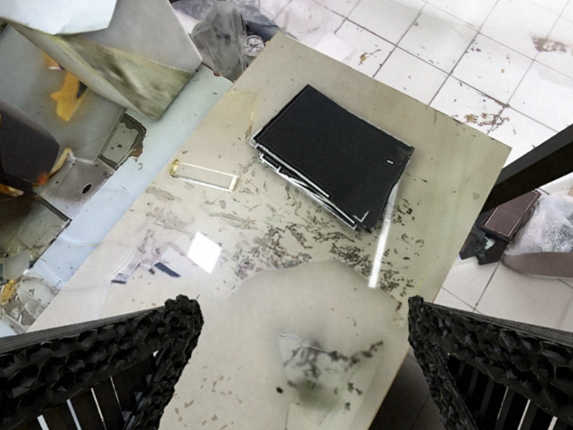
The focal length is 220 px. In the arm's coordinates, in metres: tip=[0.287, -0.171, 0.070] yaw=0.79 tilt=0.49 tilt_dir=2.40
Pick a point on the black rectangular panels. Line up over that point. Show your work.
Black rectangular panels: pixel (356, 146)
Where the gripper would land: (307, 302)
Error right in the picture ≈ 0.044 m
Error up in the picture ≈ 0.136 m
Picture right, in the arm's axes = (cos(yaw), sin(yaw)) = (cos(0.79), sin(0.79)) = (0.704, 0.710)
Picture up, in the arm's axes = (-sin(yaw), cos(yaw)) = (-0.710, 0.704)
Move = error right · picture right + error up · picture up = 0.044 · (0.704, 0.710) + 0.136 · (-0.710, 0.704) = (-0.066, 0.127) m
Goal = tip + move = (0.287, -0.171) + (-0.066, 0.127) = (0.221, -0.044) m
Length of the move = √((-0.066)² + 0.127²) = 0.143 m
Already lined up (within 0.02 m)? 0.143 ≥ 0.02, so no
